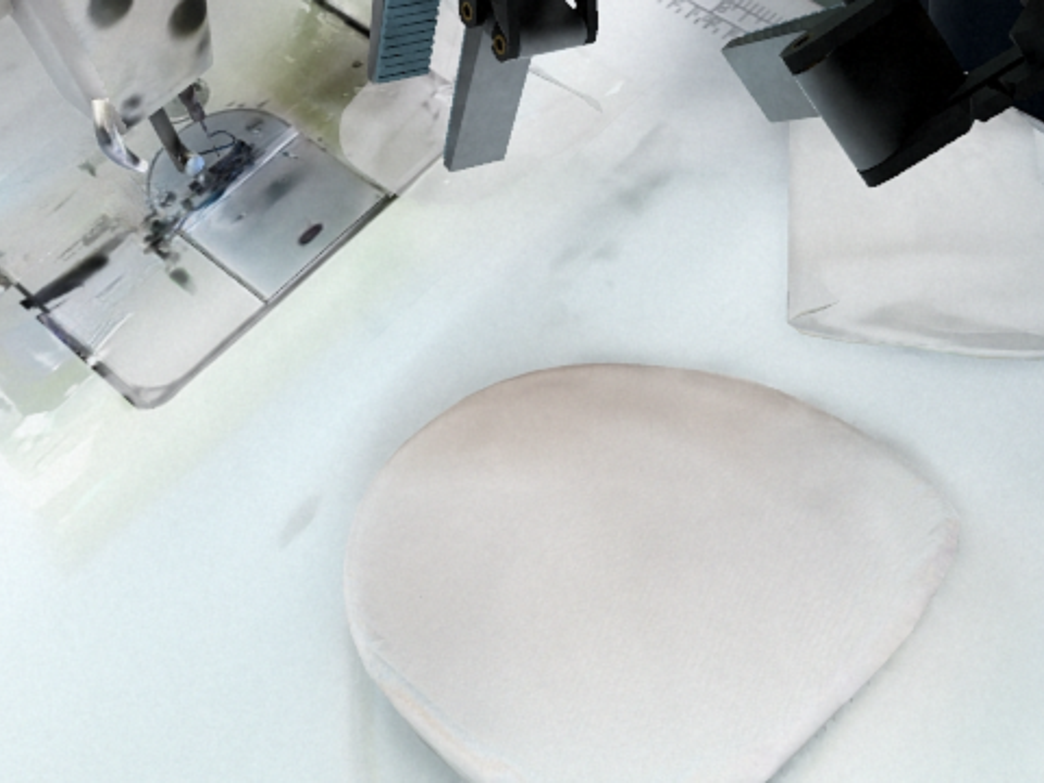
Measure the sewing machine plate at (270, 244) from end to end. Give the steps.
Real size ≈ 6.5 cm
Endpoints: (219, 265), (338, 159)
Size in the image = sqrt((338 - 219)^2 + (265 - 159)^2) = 159 px
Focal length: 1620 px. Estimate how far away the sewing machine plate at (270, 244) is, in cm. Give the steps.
Depth = focal length * real size / size in the image = 1620 * 6.5 / 159 = 66.2 cm
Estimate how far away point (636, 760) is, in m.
0.48
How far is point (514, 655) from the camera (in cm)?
49.4
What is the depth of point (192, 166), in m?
0.63
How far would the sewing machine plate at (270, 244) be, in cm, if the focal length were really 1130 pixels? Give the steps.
Depth = focal length * real size / size in the image = 1130 * 6.5 / 159 = 46.2 cm
